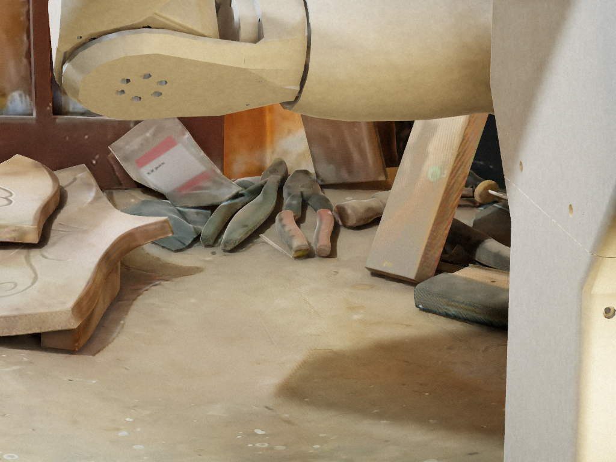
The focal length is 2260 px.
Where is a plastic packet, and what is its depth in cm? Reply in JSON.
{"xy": [190, 183], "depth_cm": 220.2}
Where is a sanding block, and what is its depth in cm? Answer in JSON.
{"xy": [438, 293], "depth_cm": 193.8}
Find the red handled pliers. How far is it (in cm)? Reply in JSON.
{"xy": [301, 192], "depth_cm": 221.7}
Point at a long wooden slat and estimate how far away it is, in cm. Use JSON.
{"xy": [427, 169], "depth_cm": 203.2}
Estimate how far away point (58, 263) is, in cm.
194.2
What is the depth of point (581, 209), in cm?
129.8
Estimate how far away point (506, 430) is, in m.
1.480
